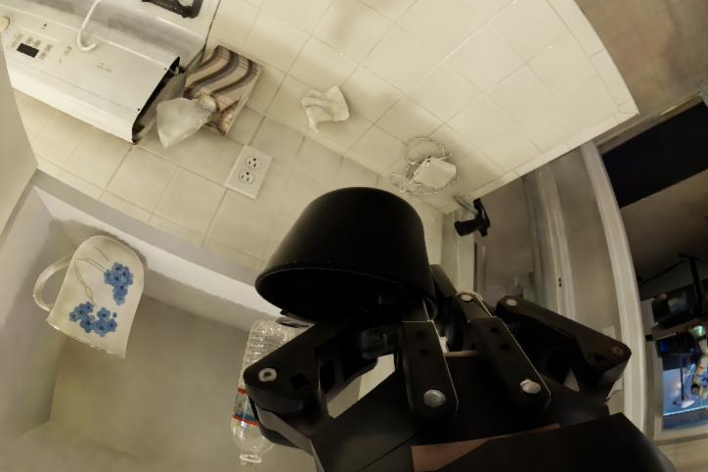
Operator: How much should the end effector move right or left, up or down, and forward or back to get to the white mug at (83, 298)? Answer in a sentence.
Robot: The white mug at (83, 298) is 10.6 inches left, 1.2 inches down and 0.5 inches forward.
